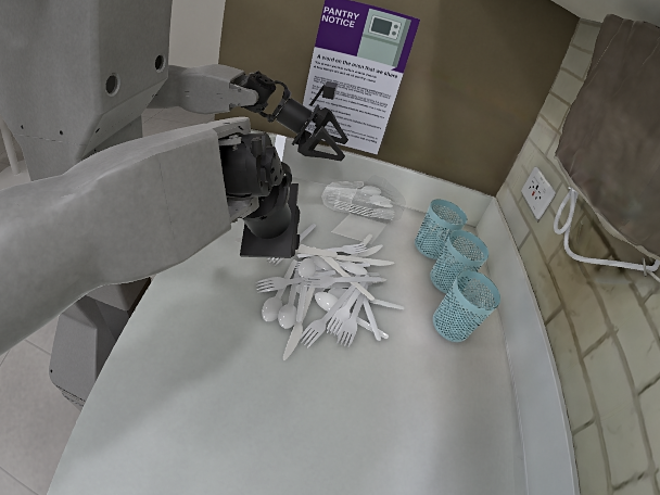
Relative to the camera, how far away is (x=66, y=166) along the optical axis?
0.40 meters

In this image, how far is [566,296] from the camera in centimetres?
48.7

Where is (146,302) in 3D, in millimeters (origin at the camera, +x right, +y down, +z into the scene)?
(-313, 93, 514)

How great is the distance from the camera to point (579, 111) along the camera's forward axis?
353 millimetres

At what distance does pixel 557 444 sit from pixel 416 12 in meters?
0.84

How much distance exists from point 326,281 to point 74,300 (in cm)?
46.7

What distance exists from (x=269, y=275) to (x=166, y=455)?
365mm

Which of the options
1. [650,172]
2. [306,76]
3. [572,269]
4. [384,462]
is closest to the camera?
[650,172]

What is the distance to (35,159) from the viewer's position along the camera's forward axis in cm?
39.3

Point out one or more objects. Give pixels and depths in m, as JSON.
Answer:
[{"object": "blue cup", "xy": [455, 290], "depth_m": 0.550}, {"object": "white power cord", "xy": [573, 201], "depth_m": 0.456}, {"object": "white knife", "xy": [295, 339], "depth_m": 0.531}]

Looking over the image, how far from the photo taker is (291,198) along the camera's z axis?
433 millimetres

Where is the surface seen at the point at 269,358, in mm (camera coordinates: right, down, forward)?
(-93, 172, 499)

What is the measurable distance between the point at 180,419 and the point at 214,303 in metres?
0.21

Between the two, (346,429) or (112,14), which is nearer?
(112,14)

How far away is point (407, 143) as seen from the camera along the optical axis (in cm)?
79.0

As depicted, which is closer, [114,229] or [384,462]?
[114,229]

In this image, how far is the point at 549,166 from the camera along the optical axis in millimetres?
608

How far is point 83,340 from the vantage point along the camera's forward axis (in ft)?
2.71
